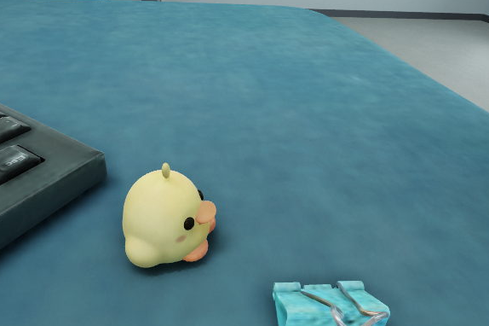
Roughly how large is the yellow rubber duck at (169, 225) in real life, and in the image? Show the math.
Actual span: about 3.6 cm
Endpoints: (162, 164), (174, 261)
Apparent span = sqrt((174 - 162)^2 + (261 - 164)^2) = 98 px
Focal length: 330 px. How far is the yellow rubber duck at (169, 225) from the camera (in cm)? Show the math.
Depth = focal length * actual span / apparent span = 330 * 3.6 / 98 = 12.1 cm
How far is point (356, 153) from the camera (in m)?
0.193
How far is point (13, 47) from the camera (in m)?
0.293
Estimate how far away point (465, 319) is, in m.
0.113
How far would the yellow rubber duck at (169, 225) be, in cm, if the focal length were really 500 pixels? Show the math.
Depth = focal length * actual span / apparent span = 500 * 3.6 / 98 = 18.4 cm
